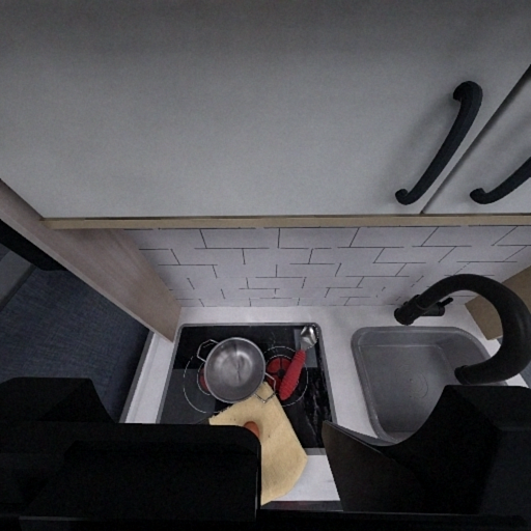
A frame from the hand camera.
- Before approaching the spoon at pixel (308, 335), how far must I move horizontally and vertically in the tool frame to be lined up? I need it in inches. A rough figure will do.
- Right 3 inches and down 3 inches
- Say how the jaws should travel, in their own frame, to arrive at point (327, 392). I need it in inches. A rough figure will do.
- Right 4 inches, down 6 inches and forward 7 inches
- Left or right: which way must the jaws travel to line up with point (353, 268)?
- Right
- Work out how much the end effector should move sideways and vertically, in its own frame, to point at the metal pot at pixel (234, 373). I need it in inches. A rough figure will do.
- Left 2 inches and down 5 inches
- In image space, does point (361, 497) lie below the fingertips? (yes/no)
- Yes
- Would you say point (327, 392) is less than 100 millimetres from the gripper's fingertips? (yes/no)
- No
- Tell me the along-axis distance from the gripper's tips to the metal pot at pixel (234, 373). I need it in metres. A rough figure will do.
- About 0.20 metres
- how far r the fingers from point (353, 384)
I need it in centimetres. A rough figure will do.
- About 28 centimetres
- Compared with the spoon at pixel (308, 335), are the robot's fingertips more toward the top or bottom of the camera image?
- Bottom
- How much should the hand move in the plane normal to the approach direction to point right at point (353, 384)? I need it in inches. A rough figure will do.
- Right 6 inches and down 6 inches
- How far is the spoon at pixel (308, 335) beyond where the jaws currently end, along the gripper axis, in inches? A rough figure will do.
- About 10 inches
